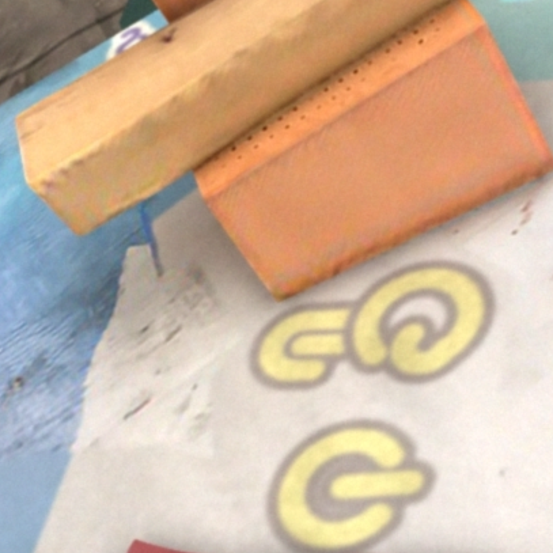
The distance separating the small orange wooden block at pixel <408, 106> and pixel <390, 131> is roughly 1.0 cm.
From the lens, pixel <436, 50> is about 45.5 cm away.
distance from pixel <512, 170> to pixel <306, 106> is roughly 7.3 cm
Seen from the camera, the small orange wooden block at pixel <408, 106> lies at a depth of 46.2 cm.
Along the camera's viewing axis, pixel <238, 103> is 47.0 cm out.
